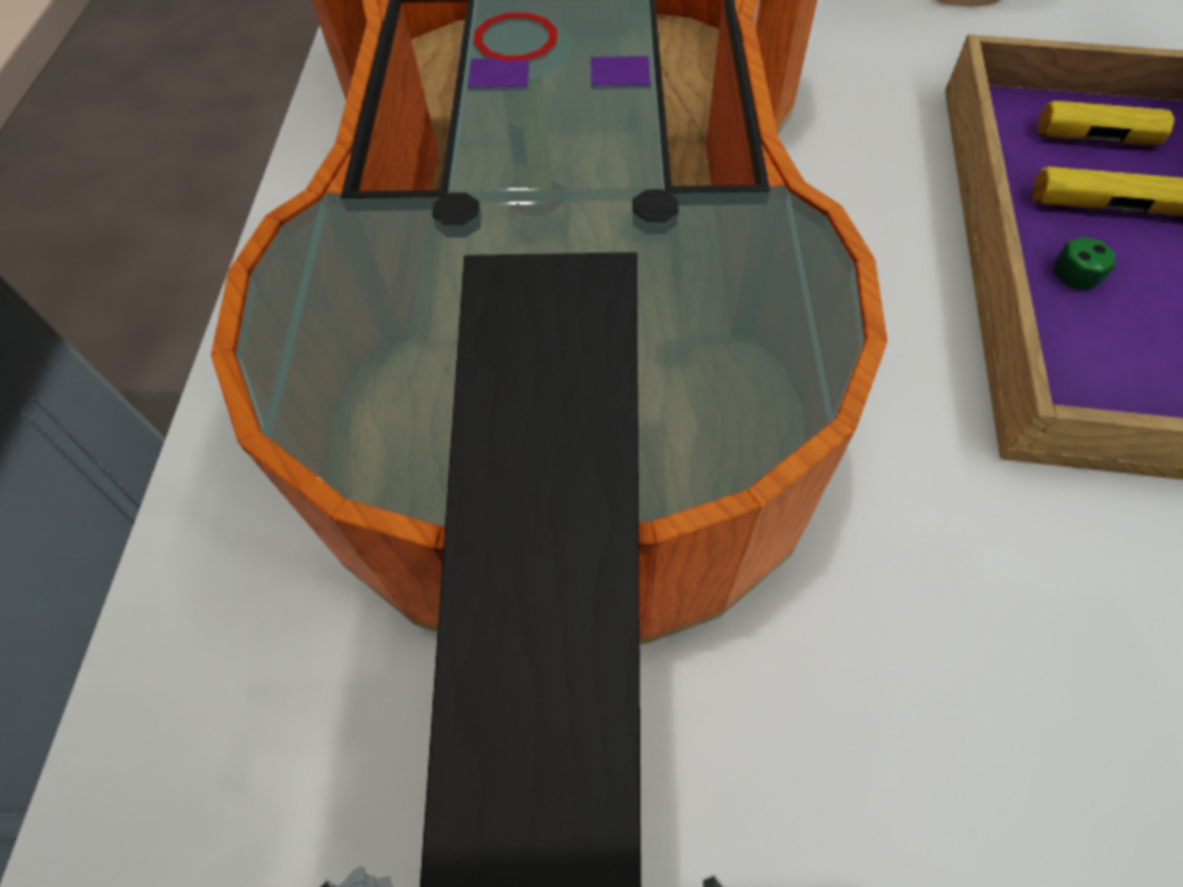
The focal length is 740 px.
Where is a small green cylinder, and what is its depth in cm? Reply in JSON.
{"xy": [1079, 261], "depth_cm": 21.7}
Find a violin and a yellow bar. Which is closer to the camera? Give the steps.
Violin: at (565, 411), depth ≈ 12.6 cm
Yellow bar: at (1051, 117), depth ≈ 25.1 cm
Comparison: 12.6 < 25.1
Closer to the camera: violin
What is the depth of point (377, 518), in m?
0.12
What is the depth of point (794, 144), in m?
0.27
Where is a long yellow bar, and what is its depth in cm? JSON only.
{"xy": [1158, 194], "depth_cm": 23.1}
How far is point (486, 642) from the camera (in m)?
0.11
